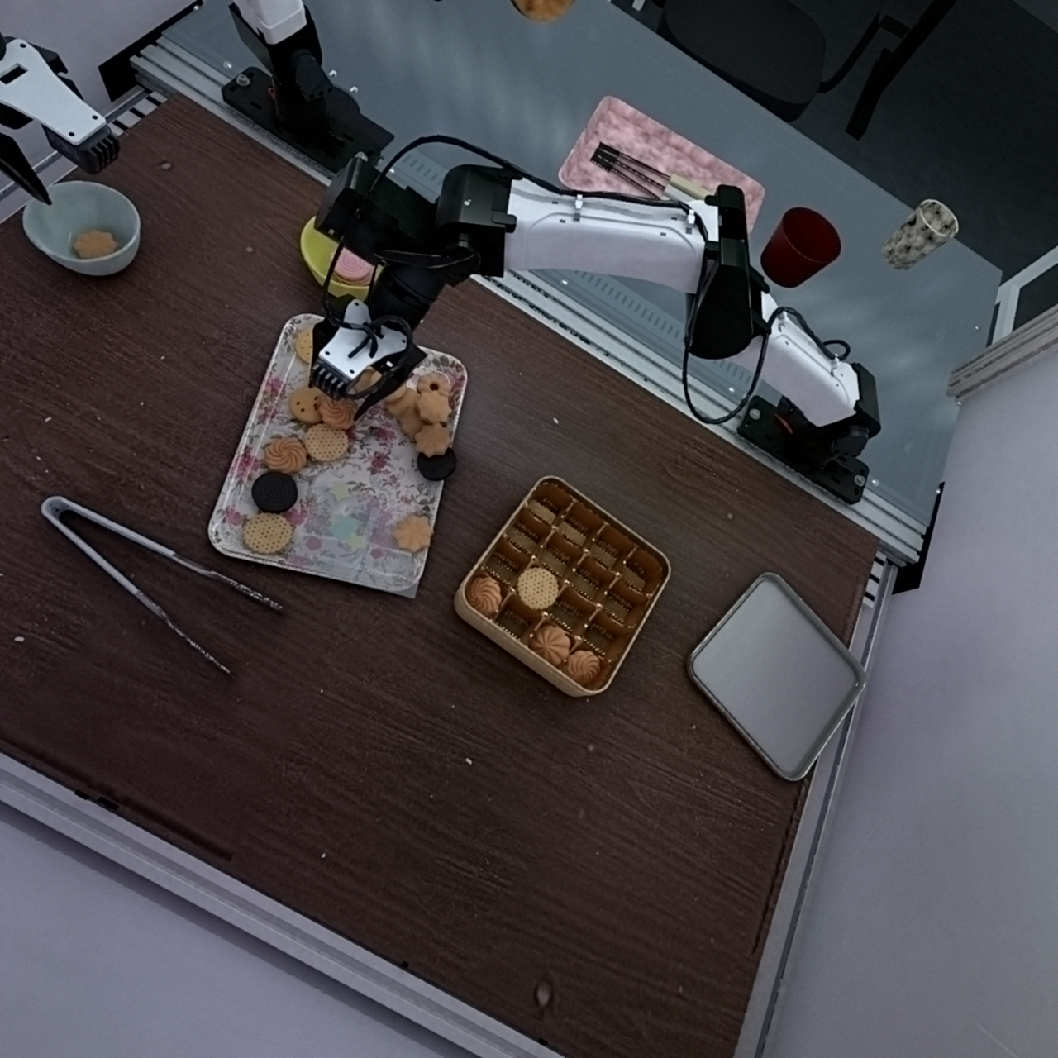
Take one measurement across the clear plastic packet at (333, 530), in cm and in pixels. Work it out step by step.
True span ~ 6.6 cm
Edge pixels: (305, 518), (363, 543)
Span in pixels = sqrt((363 - 305)**2 + (543 - 518)**2) = 63 px
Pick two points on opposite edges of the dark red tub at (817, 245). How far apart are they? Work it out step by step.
True span ~ 9.4 cm
Edge pixels: (779, 222), (816, 273)
Span in pixels = sqrt((816 - 779)**2 + (273 - 222)**2) = 63 px
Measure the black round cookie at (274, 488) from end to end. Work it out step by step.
True span ~ 4.7 cm
Edge pixels: (274, 471), (274, 513)
Span in pixels = 513 - 471 = 42 px
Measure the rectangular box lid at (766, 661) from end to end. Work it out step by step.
True span ~ 19.1 cm
Edge pixels: (723, 615), (833, 734)
Span in pixels = sqrt((833 - 723)**2 + (734 - 615)**2) = 162 px
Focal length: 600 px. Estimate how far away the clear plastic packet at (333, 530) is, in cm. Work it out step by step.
Distance from the camera = focal length * true span / span in pixels = 600 * 6.6 / 63 = 62.9 cm
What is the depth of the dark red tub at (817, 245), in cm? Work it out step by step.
Distance from the camera = focal length * true span / span in pixels = 600 * 9.4 / 63 = 89.5 cm
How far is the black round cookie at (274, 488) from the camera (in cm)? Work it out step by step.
Distance from the camera = focal length * true span / span in pixels = 600 * 4.7 / 42 = 67.1 cm
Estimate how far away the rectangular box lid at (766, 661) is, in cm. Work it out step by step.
Distance from the camera = focal length * true span / span in pixels = 600 * 19.1 / 162 = 70.7 cm
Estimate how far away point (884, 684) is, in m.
0.79
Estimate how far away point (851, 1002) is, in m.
0.59
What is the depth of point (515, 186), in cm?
51.5
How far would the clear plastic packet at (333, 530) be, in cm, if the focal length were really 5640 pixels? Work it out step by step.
Distance from the camera = focal length * true span / span in pixels = 5640 * 6.6 / 63 = 590.9 cm
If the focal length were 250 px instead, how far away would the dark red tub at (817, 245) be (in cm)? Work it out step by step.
Distance from the camera = focal length * true span / span in pixels = 250 * 9.4 / 63 = 37.3 cm
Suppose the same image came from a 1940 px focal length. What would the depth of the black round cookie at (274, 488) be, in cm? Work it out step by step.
Distance from the camera = focal length * true span / span in pixels = 1940 * 4.7 / 42 = 217.1 cm
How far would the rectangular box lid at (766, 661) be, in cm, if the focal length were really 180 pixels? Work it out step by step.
Distance from the camera = focal length * true span / span in pixels = 180 * 19.1 / 162 = 21.2 cm
